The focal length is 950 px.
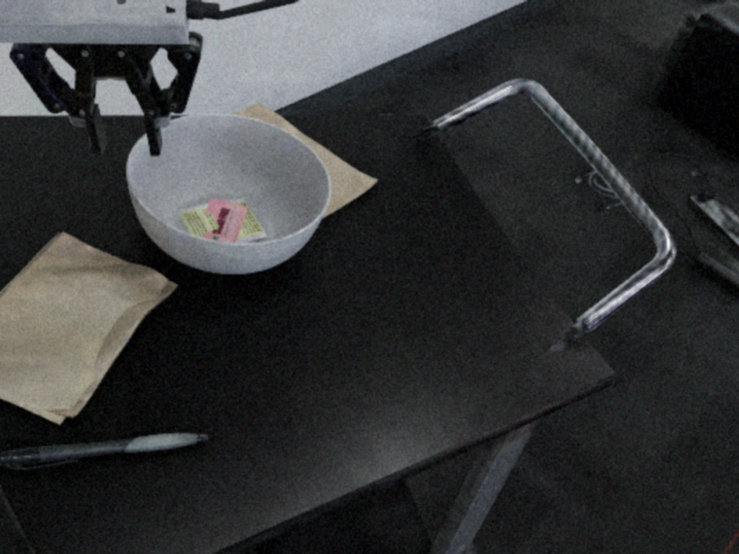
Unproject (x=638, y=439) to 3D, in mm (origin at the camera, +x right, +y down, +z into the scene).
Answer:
(593, 359, 2076)

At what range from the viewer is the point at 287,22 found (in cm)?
228.8

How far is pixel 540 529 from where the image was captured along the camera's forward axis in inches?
73.16

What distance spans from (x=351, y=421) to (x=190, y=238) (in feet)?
0.62

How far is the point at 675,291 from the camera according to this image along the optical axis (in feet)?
8.07

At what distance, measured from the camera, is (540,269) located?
2403 mm

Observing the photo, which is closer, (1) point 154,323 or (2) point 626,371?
(1) point 154,323

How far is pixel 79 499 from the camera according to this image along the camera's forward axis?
2.089ft

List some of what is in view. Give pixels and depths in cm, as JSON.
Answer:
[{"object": "brown paper", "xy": [28, 335], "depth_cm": 71.8}, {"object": "pen", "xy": [96, 448], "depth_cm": 65.5}, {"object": "pink sweetener packet", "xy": [229, 227], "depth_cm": 83.4}, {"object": "grey bowl", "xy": [187, 148], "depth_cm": 85.9}]

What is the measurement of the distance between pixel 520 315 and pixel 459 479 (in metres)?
1.12

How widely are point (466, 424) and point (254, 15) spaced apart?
5.361ft

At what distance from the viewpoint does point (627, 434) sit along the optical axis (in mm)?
2081

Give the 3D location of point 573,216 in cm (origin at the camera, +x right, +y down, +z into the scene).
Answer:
(55.9, -16.5, 258.7)

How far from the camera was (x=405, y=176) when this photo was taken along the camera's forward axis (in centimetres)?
95.5

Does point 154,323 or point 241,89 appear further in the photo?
point 241,89

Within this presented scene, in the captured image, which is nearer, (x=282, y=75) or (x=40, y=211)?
(x=40, y=211)

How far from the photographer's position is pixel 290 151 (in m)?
0.86

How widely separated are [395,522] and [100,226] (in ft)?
1.79
